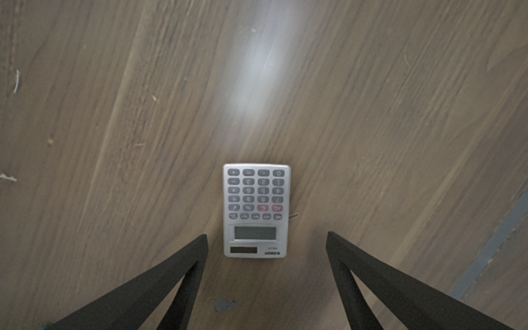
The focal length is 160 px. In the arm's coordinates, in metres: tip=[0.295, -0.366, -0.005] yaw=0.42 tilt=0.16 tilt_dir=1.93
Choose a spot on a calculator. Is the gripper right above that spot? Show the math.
Calculator: pixel (261, 210)
Spot straight below the gripper: (265, 216)
Gap right in the picture ≈ -0.004 m
Gap up in the picture ≈ 0.006 m
Picture right, in the arm's axes = (cos(yaw), sin(yaw)) = (cos(0.42), sin(0.42)) = (0.913, 0.408)
Picture up, in the arm's axes = (-sin(yaw), cos(yaw)) = (-0.408, 0.913)
Move = gap right · picture right + gap up · picture up = -0.004 · (0.913, 0.408) + 0.006 · (-0.408, 0.913) = (-0.006, 0.004) m
Target = tip + move = (0.295, -0.366) + (-0.006, 0.004) = (0.289, -0.362) m
Distance to move = √((-0.006)² + 0.004²) = 0.007 m
Lined up (within 0.02 m)? 0.007 < 0.02, so yes
